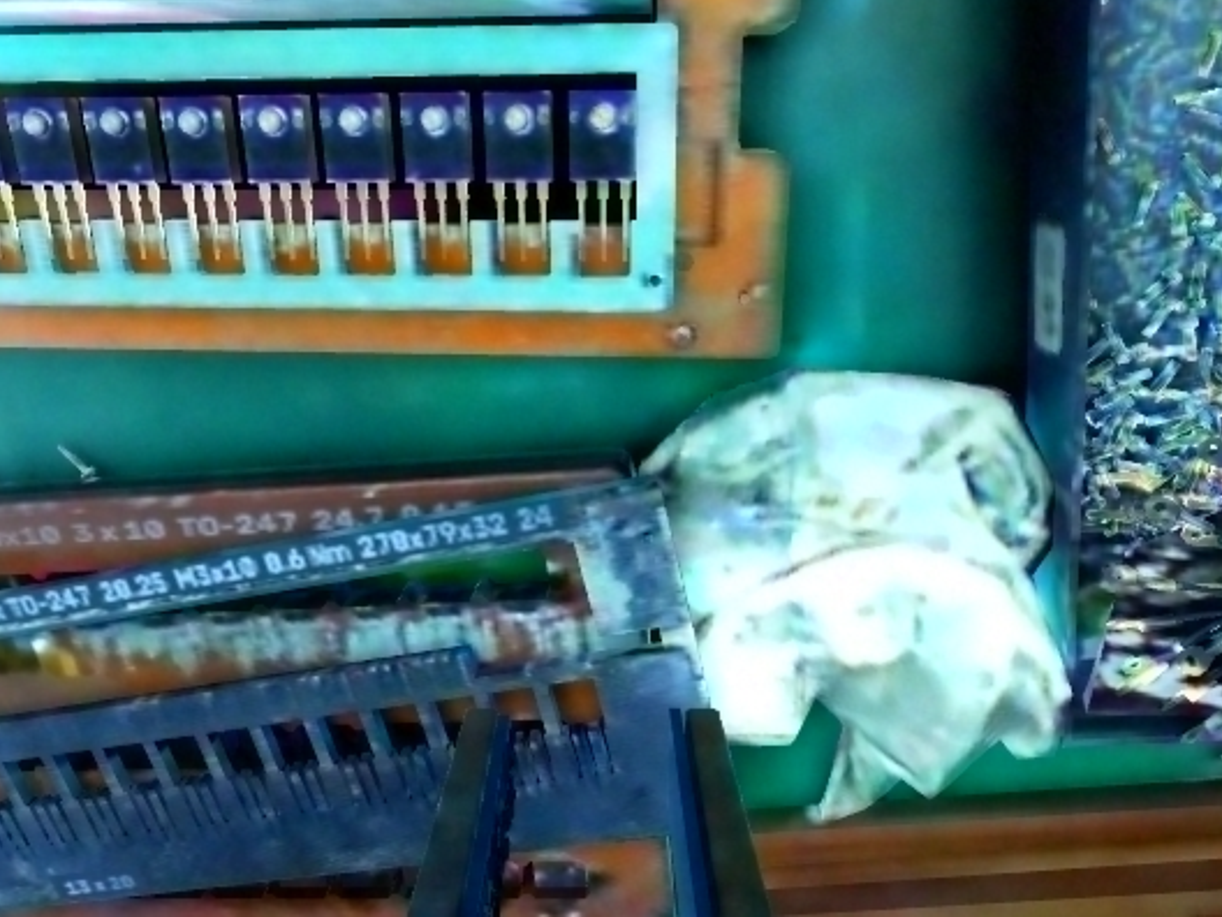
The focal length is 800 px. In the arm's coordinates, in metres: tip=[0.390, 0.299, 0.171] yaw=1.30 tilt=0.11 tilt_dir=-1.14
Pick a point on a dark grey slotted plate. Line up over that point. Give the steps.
Dark grey slotted plate: at (100, 834)
Where the gripper would land: (621, 508)
Error right in the image ≈ -0.190 m
Error up in the image ≈ -0.140 m
Image right, in the arm's axes = (cos(yaw), sin(yaw)) = (cos(1.30), sin(1.30)) = (0.267, 0.964)
Image up, in the arm's axes = (-sin(yaw), cos(yaw)) = (-0.964, 0.267)
Move = error right * image right + error up * image up = -0.190 * (0.267, 0.964) + (-0.140) * (-0.964, 0.267) = (0.084, -0.221) m
New position = tip + move = (0.390, 0.299) + (0.084, -0.221) = (0.474, 0.078) m
Distance to move = sqrt(0.084^2 + (-0.221)^2) = 0.236 m
Lined up already (within 0.02 m)? 0.236 >= 0.02, so no
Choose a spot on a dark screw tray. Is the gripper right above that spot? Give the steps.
Dark screw tray: at (1075, 123)
Where the gripper would land: (621, 508)
Error right in the image ≈ 0.107 m
Error up in the image ≈ 0.109 m
Image right, in the arm's axes = (cos(yaw), sin(yaw)) = (cos(1.30), sin(1.30)) = (0.267, 0.964)
Image up, in the arm's axes = (-sin(yaw), cos(yaw)) = (-0.964, 0.267)
Move = error right * image right + error up * image up = 0.107 * (0.267, 0.964) + 0.109 * (-0.964, 0.267) = (-0.077, 0.132) m
New position = tip + move = (0.390, 0.299) + (-0.077, 0.132) = (0.313, 0.431) m
Distance to move = sqrt((-0.077)^2 + 0.132^2) = 0.153 m
Lined up (within 0.02 m)? 0.153 >= 0.02, so no
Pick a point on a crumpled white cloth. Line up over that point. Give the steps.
Crumpled white cloth: at (929, 533)
Where the gripper would land: (621, 508)
Error right in the image ≈ 0.086 m
Error up in the image ≈ -0.001 m
Image right, in the arm's axes = (cos(yaw), sin(yaw)) = (cos(1.30), sin(1.30)) = (0.267, 0.964)
Image up, in the arm's axes = (-sin(yaw), cos(yaw)) = (-0.964, 0.267)
Move = error right * image right + error up * image up = 0.086 * (0.267, 0.964) + (-0.001) * (-0.964, 0.267) = (0.024, 0.083) m
New position = tip + move = (0.390, 0.299) + (0.024, 0.083) = (0.414, 0.382) m
Distance to move = sqrt(0.024^2 + 0.083^2) = 0.086 m
Lined up already (within 0.02 m)? 0.086 >= 0.02, so no
